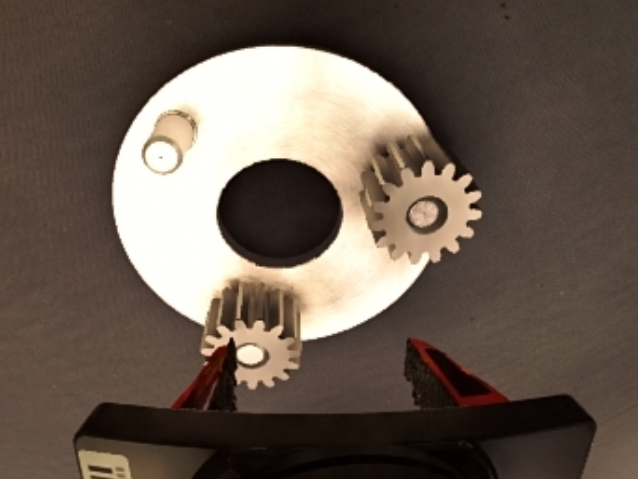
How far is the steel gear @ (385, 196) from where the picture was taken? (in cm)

17.6

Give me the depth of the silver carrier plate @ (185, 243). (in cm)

20.7

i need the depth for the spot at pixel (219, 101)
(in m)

0.176

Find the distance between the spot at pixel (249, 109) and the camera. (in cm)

17.8

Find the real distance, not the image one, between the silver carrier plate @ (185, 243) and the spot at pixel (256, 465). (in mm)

135

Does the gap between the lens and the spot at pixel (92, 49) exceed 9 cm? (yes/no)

yes

